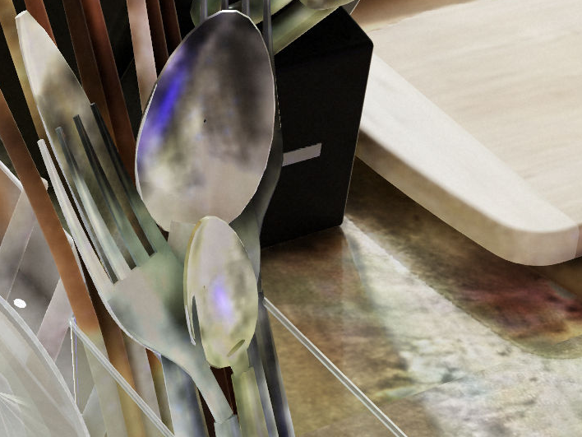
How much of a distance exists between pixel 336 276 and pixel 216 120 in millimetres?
332

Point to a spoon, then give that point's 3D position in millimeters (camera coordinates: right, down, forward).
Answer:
(192, 179), at (-26, -10, 524)

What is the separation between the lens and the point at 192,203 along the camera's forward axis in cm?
52.4

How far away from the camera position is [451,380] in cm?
79.3

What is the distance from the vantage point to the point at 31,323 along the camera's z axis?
715 mm

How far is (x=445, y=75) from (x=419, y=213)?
7.6cm

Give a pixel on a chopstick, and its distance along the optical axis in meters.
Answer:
[14,150], 0.538 meters

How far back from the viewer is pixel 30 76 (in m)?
0.500

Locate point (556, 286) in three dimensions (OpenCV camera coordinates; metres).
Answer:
(0.115, 0.030, 0.850)

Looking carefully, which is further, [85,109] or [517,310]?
[517,310]

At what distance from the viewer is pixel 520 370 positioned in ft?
2.627

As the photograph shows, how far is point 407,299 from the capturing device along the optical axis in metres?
0.838

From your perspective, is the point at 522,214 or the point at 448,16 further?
the point at 448,16

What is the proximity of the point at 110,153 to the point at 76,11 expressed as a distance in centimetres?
5.7

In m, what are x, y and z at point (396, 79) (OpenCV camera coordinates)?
(0.050, -0.065, 0.922)

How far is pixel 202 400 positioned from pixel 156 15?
4.48 inches

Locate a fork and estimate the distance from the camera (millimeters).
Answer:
(133, 308), 511 millimeters

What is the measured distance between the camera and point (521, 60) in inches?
37.10

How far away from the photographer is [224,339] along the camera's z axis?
536 mm

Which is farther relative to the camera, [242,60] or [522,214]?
[522,214]
